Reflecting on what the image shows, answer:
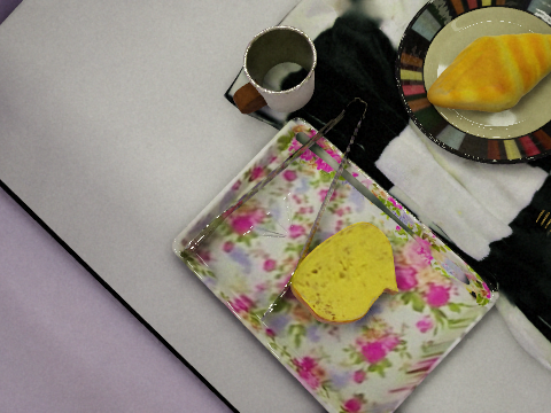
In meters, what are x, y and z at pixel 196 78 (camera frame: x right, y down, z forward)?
(-0.099, -0.161, 0.748)

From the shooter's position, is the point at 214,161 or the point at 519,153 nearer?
the point at 519,153

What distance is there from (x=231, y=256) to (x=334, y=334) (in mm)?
147

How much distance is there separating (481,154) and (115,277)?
442 millimetres

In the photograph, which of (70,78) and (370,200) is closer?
(370,200)

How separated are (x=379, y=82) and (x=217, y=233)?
10.17 inches

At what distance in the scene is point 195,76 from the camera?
74.9 centimetres

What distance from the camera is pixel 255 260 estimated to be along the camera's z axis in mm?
687

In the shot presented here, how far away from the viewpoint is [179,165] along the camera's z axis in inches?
28.61

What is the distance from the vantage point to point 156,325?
27.16 inches

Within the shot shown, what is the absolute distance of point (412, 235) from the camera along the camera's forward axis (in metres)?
0.669

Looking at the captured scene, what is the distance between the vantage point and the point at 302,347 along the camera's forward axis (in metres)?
0.660

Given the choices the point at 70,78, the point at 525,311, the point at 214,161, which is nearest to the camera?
the point at 525,311

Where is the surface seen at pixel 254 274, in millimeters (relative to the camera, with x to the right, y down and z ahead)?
(-24, 78, 684)

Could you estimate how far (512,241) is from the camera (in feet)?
2.114

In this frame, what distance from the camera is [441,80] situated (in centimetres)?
66.2

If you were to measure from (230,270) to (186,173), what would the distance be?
131 mm
